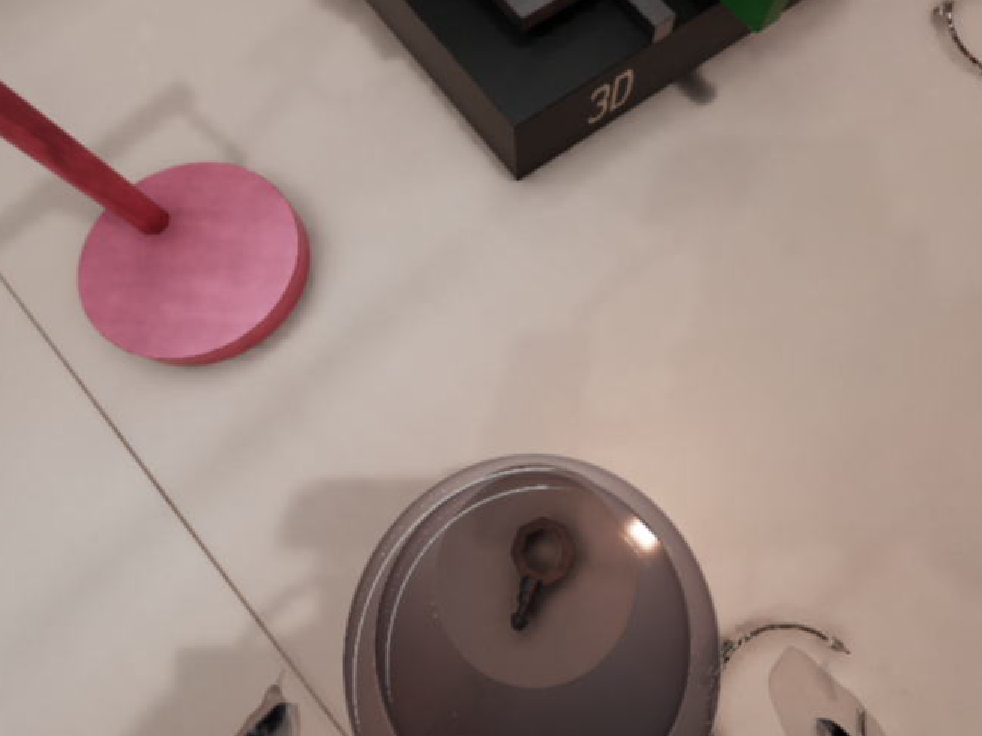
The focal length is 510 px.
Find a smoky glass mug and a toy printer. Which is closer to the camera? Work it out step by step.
Smoky glass mug: pixel (505, 700), depth ≈ 8.4 cm
Toy printer: pixel (517, 68), depth ≈ 19.4 cm
Comparison: 8.4 < 19.4
Closer: smoky glass mug
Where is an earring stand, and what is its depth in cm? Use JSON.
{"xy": [197, 261], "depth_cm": 19.6}
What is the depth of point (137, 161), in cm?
22.1
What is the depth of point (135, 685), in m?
0.168
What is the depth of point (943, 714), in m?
0.169
